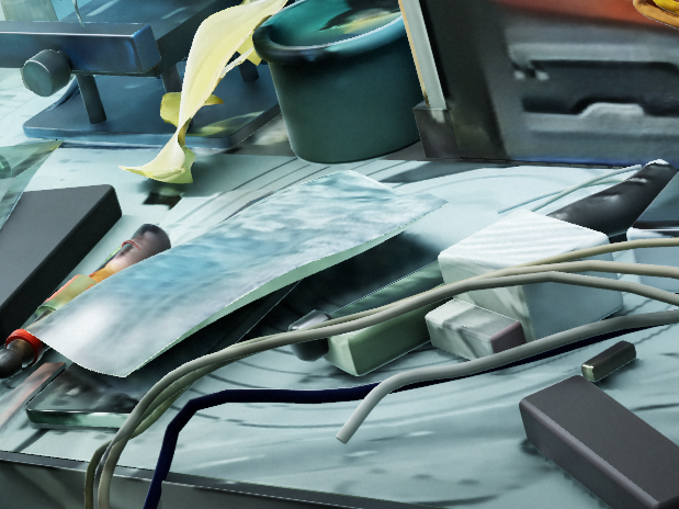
Comparing the spot at pixel column 495, row 9 with the black rectangular block @ column 575, row 439, the object at greater depth is the spot at pixel column 495, row 9.
Comparing the spot at pixel column 316, row 453 with the spot at pixel column 8, row 114, the object at greater depth is the spot at pixel column 8, row 114.
Comparing the spot at pixel column 433, row 405 with the spot at pixel column 450, row 146, the object at greater depth is the spot at pixel column 450, row 146.
The depth of the yellow cloth @ column 206, row 41 is 1.36 m.
